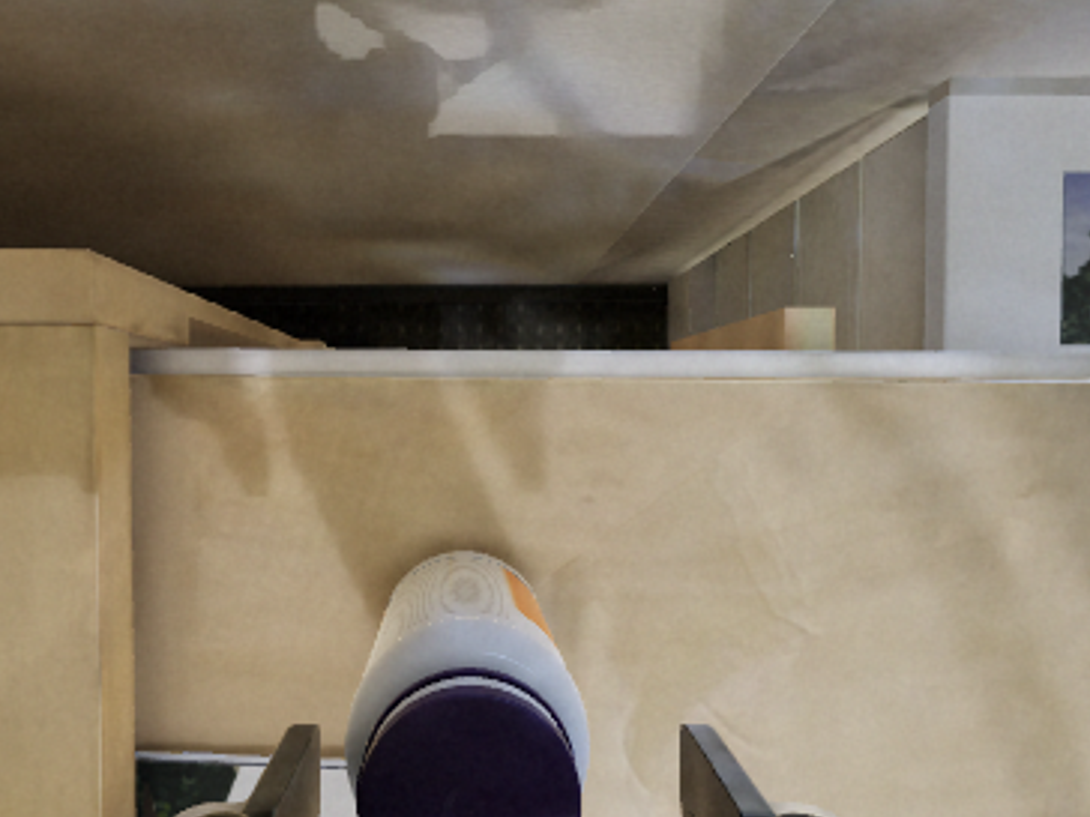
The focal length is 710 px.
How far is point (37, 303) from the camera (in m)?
0.183
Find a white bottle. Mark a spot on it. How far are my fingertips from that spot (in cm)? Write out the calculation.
Where the fingertips would meet: at (498, 750), depth ≈ 16.4 cm
White bottle: at (414, 656), depth ≈ 13.7 cm
Ahead = object depth - fingertip depth = 13.7 - 16.4 = -2.7 cm
Right of the fingertips ≈ -1.7 cm
Down from the fingertips ≈ -3.0 cm
Total distance = sqrt(ahead^2 + right^2 + down^2) = sqrt((-2.7)^2 + (-1.7)^2 + (-3.0)^2) = 4.4 cm
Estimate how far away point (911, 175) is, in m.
0.337
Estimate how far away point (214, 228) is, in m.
0.550
